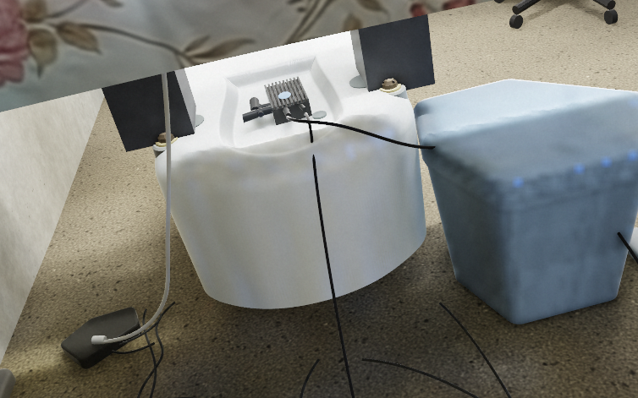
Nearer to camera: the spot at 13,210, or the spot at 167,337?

The spot at 167,337.

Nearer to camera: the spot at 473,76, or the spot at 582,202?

The spot at 582,202.

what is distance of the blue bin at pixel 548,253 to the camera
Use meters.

~1.23 m.

